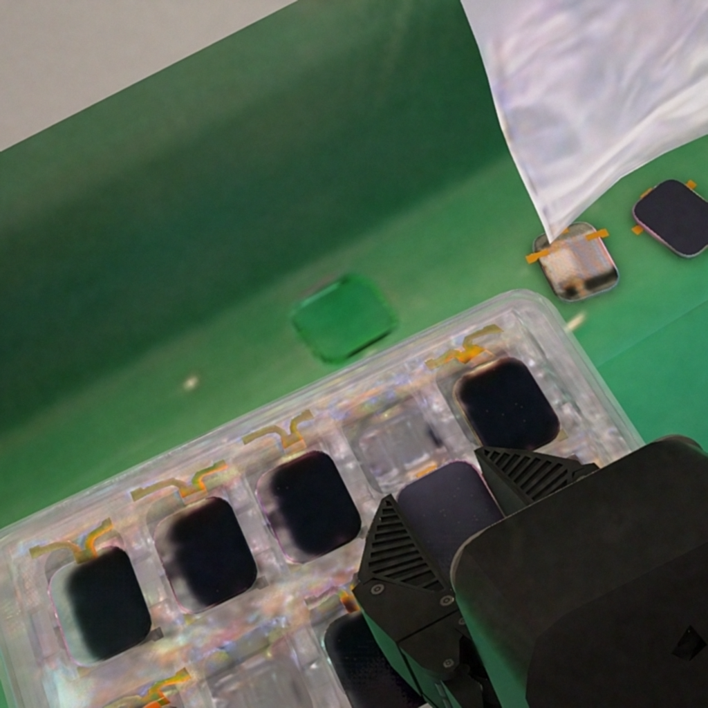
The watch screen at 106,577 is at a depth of 41.1 centimeters.
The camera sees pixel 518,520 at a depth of 14.9 centimeters.
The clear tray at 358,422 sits 43.2 centimeters from the camera.
